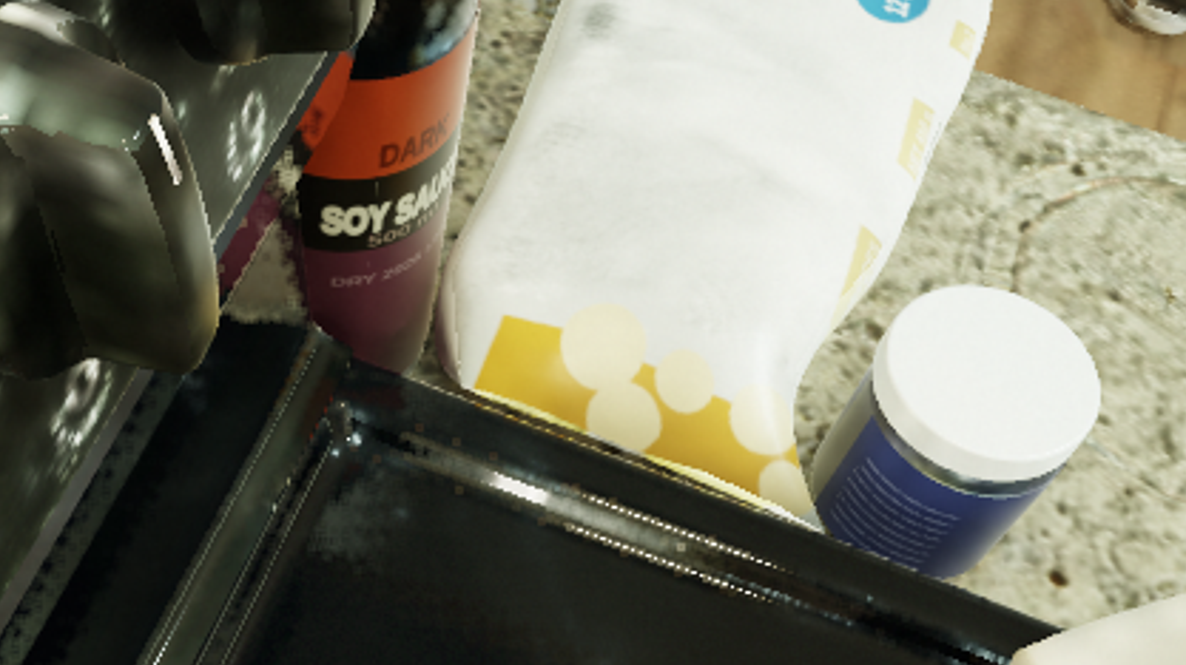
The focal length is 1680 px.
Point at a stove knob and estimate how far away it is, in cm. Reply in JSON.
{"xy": [103, 268], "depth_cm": 25.0}
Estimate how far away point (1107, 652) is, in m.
0.217
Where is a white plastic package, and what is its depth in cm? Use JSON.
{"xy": [666, 220], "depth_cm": 54.4}
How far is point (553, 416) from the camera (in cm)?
51.4
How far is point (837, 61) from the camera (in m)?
0.612
